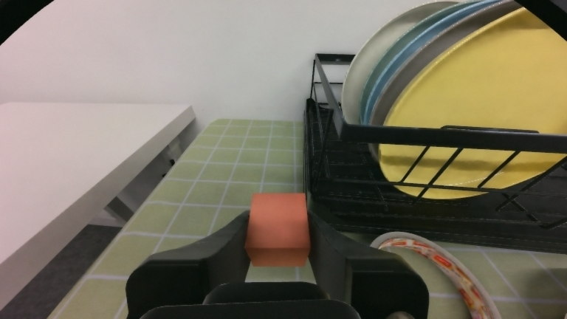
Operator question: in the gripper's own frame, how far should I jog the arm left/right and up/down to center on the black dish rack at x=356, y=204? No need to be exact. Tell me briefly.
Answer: Shift 9 cm to the right and 2 cm down.
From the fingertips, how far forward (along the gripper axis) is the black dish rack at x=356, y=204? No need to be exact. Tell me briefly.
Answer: I'd say 8 cm.
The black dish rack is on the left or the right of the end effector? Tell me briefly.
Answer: Looks like right.
